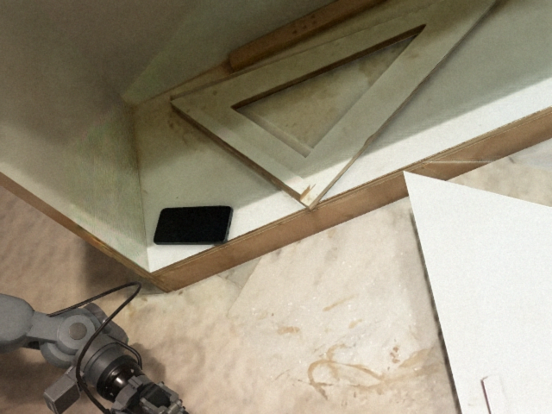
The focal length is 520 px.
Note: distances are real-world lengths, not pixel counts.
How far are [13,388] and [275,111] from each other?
2.661 ft

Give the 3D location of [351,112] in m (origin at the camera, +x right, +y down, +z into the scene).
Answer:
(0.145, -0.181, 0.994)

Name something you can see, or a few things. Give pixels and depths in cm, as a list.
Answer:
- wooden batten [331, 18]: 114.1 cm
- black phone [189, 219]: 101.4 cm

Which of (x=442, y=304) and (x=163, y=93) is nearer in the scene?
(x=442, y=304)

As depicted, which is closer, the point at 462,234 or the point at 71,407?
the point at 462,234

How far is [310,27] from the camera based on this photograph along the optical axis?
1150 millimetres

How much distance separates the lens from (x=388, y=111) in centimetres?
96.4

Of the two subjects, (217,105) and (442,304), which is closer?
(442,304)

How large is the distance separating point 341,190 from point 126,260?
413 mm

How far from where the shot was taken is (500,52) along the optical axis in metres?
0.963

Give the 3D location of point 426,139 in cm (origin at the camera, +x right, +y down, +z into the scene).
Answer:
(26.9, -12.1, 92.6)

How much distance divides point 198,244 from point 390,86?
47.4cm

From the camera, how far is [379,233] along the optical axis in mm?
976

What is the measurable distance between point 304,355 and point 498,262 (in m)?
0.372

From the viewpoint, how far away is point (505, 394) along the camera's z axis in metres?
0.648

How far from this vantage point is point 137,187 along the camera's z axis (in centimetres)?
110.6

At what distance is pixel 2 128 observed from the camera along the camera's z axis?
0.738 meters

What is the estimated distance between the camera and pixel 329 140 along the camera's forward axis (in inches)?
38.60
